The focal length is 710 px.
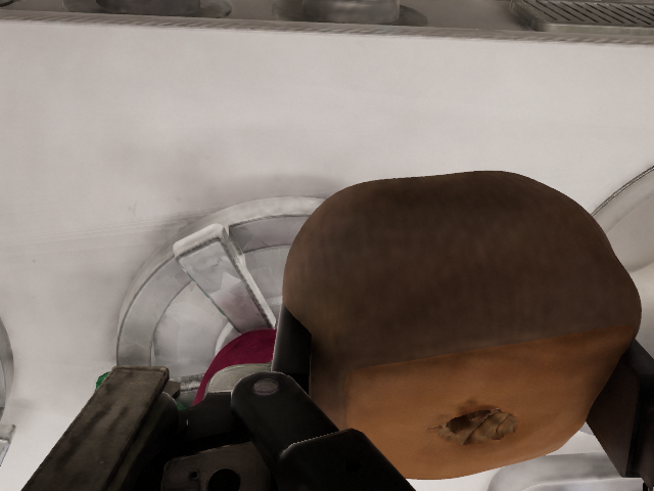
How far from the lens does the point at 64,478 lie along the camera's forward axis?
91mm

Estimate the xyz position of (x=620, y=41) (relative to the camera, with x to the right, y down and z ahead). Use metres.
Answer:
(0.102, -0.071, 0.247)

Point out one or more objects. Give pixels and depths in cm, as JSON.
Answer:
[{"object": "orange brown block", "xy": [483, 341], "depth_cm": 13.2}]

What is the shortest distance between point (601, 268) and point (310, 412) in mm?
62

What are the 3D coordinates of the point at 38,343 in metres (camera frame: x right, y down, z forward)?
(-0.110, 0.037, 0.272)

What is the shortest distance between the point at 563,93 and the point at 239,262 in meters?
0.128

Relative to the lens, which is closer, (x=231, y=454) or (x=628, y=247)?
(x=231, y=454)

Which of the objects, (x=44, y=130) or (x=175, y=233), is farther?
(x=175, y=233)

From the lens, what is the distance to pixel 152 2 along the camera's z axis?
24.5 cm

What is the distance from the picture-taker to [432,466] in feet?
0.533

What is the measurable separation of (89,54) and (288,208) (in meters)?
0.081

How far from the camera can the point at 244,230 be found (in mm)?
246

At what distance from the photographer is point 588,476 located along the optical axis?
1.134ft

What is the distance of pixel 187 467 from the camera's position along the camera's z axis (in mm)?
113

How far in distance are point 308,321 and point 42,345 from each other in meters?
0.166

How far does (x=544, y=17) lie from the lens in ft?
0.912

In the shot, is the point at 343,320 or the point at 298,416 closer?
the point at 298,416

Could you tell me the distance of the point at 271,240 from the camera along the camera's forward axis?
0.821 ft
